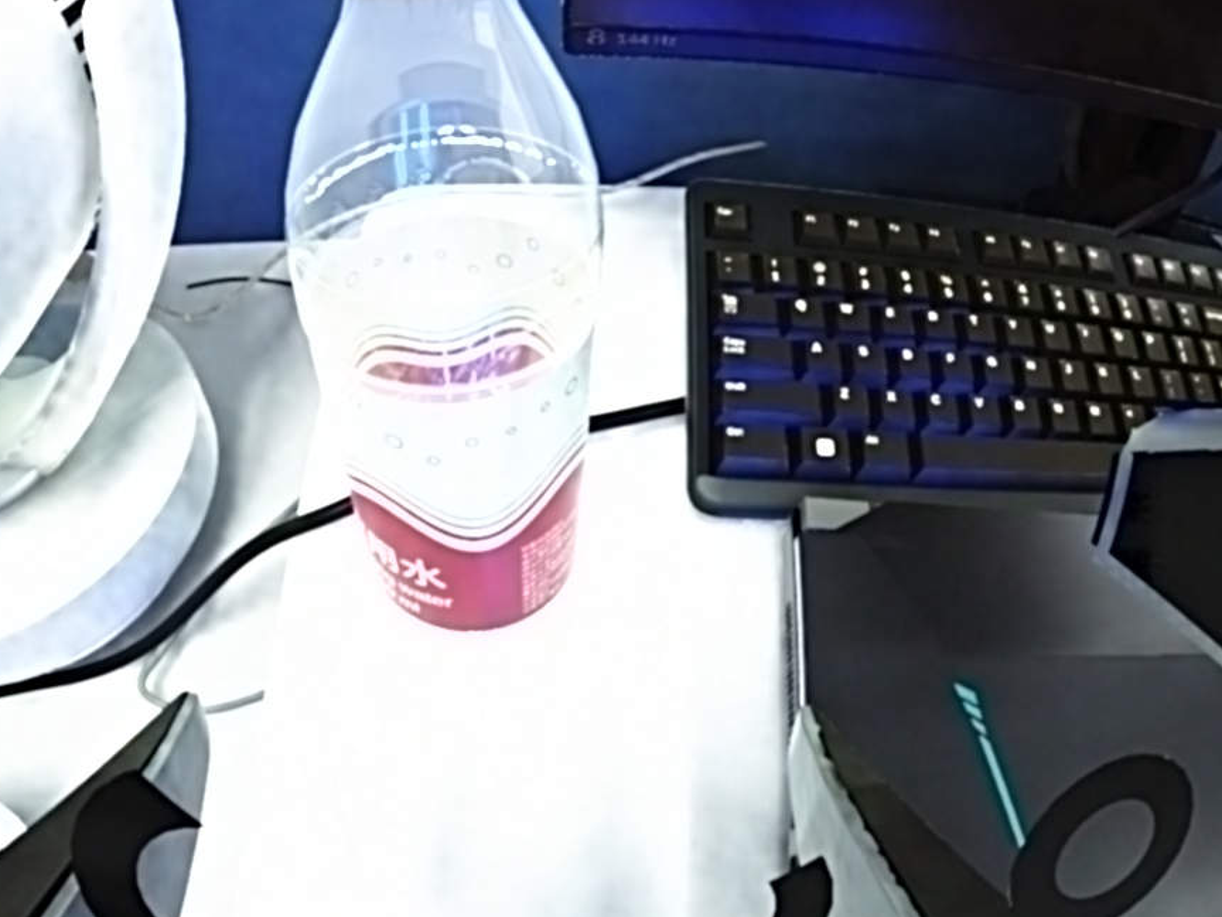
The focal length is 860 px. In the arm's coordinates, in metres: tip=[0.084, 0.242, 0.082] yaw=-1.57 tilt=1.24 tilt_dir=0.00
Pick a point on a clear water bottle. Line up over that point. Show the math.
Clear water bottle: at (464, 370)
Going straight down, the gripper lands at: (515, 898)
Error right in the image ≈ -0.007 m
Error up in the image ≈ 0.067 m
Image right, in the arm's axes = (cos(yaw), sin(yaw)) = (cos(-1.57), sin(-1.57)) = (0.001, -1.000)
Image up, in the arm's axes = (-sin(yaw), cos(yaw)) = (1.000, 0.001)
Move = error right × image right + error up × image up = -0.007 × (0.001, -1.000) + 0.067 × (1.000, 0.001) = (0.067, 0.007) m
Goal = tip + move = (0.084, 0.242) + (0.067, 0.007) = (0.151, 0.249) m
Length of the move = √(0.067² + 0.007²) = 0.067 m
Lined up before moving (within 0.02 m)? 0.067 ≥ 0.02, so no
